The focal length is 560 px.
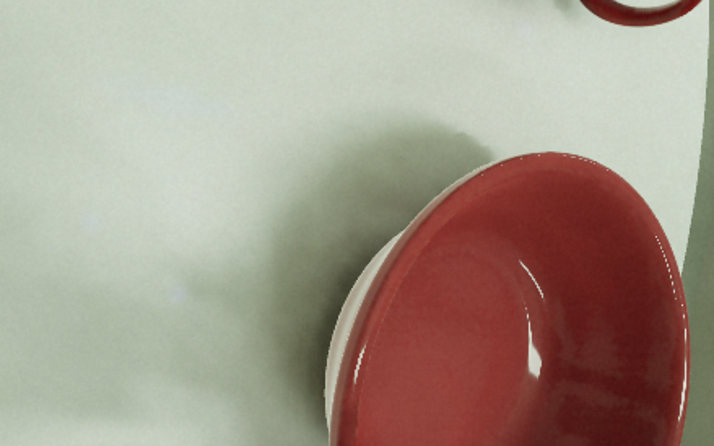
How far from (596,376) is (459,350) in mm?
64

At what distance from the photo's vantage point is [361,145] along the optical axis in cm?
21.2

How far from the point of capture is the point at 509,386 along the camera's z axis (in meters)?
0.25

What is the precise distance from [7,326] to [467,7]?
203 mm

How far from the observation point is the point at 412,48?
8.71 inches

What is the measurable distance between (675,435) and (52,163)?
24.6 centimetres

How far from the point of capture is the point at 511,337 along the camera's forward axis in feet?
0.83

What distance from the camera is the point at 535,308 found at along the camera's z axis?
0.26 meters

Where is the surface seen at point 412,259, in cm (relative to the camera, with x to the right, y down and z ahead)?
(1.5, 1.0, 15.5)

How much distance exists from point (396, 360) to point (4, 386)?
0.423 feet

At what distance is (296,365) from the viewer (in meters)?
0.20

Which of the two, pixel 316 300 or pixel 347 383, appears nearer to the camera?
pixel 347 383

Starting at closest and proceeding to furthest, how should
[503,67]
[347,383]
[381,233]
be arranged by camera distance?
[347,383], [381,233], [503,67]

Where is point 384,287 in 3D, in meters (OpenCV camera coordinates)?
(0.007, 0.017, 0.150)

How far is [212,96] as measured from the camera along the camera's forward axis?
0.18 meters

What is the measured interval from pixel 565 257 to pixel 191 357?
155 mm

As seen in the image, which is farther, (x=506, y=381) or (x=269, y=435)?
(x=506, y=381)

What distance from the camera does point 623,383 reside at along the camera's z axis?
0.24 m

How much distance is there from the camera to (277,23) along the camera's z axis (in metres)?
0.19

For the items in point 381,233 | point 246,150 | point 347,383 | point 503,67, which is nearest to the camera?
point 347,383

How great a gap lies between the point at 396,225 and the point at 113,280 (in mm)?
105

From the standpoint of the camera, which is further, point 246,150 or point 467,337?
point 467,337

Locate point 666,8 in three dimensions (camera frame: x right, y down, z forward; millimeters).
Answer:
(128, -89, 234)
